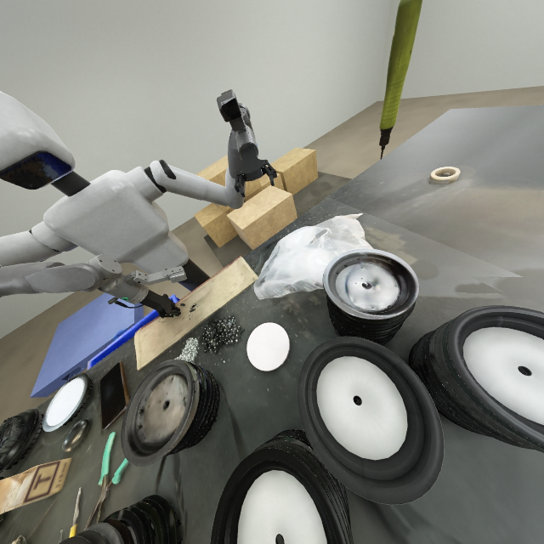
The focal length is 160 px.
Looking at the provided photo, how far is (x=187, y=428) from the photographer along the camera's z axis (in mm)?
260

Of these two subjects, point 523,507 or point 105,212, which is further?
point 105,212

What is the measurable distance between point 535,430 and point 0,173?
0.922 m

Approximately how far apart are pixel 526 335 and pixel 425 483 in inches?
8.33

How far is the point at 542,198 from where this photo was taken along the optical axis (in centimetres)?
42.9

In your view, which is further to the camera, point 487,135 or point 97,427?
point 487,135

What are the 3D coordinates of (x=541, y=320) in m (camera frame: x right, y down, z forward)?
(0.312, 0.057, 0.188)

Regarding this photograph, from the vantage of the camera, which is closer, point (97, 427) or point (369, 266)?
point (369, 266)

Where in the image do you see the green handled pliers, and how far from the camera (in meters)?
(104, 478), 0.367 meters

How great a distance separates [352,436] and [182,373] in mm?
298

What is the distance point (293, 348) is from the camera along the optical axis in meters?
0.407

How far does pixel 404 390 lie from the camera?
0.608ft

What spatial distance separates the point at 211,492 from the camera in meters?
0.308

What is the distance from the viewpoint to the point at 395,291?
26.9 centimetres

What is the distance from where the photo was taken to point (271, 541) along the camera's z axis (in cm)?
16.8

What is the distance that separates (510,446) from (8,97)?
1118 mm

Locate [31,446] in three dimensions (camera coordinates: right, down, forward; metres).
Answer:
(-0.706, 0.513, 0.476)

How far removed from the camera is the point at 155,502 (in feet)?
0.955
